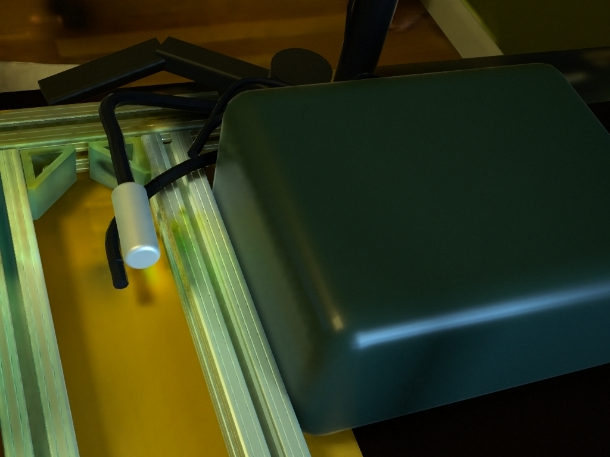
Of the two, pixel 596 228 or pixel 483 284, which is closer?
pixel 483 284

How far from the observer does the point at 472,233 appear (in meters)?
0.496

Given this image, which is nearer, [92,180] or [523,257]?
[523,257]

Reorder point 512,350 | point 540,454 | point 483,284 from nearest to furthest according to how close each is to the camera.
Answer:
point 483,284
point 512,350
point 540,454

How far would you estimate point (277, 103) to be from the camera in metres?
0.540

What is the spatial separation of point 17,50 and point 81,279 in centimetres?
136.8

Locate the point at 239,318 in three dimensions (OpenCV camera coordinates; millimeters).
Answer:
(-42, 57, 532)

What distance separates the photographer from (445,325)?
0.460 m

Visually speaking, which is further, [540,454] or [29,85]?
[29,85]

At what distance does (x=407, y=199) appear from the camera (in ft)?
1.656

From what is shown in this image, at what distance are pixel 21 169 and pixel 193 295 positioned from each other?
0.156 meters

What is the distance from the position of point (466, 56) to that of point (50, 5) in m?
0.993

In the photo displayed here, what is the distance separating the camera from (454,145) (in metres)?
0.545

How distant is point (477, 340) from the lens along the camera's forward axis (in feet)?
1.576

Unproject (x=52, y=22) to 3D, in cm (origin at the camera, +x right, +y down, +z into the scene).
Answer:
(-56.7, -46.1, 187.2)

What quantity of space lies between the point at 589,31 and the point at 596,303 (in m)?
1.317

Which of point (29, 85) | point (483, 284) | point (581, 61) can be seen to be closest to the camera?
point (483, 284)

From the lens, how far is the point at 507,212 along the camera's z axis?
0.513 meters

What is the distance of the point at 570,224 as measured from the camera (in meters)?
0.516

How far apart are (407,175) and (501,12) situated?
1.530 meters

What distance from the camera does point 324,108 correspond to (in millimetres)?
546

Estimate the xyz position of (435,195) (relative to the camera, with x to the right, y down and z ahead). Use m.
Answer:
(0.080, -0.020, 0.512)

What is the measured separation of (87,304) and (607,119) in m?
0.522
